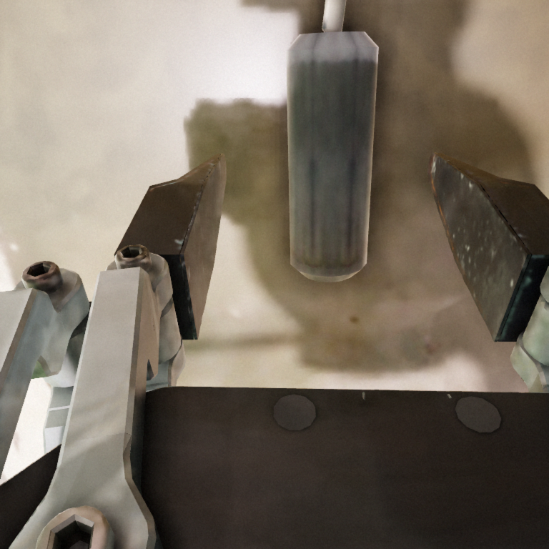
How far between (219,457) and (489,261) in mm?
69

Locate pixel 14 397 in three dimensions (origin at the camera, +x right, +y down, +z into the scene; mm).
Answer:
(-27, 13, 49)

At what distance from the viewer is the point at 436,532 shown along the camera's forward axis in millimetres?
40

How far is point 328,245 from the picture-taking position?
15.1 cm

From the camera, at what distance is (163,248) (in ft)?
0.263

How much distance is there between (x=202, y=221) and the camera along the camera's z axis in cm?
9.6

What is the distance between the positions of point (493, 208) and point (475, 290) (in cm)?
1.8

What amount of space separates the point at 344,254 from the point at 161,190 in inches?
2.88

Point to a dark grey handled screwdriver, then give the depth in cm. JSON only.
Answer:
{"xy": [324, 144], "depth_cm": 13.7}

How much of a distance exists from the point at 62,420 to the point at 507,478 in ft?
0.200

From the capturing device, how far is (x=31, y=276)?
0.220 feet

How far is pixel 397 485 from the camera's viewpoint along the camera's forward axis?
0.044m

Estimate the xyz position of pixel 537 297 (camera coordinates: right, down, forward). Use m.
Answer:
(0.047, 0.004, 0.082)

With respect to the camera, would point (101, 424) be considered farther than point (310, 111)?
No

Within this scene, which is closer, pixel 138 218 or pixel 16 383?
pixel 16 383

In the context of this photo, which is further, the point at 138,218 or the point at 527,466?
the point at 138,218

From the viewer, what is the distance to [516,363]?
8.4cm

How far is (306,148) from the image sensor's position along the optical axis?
0.140 m
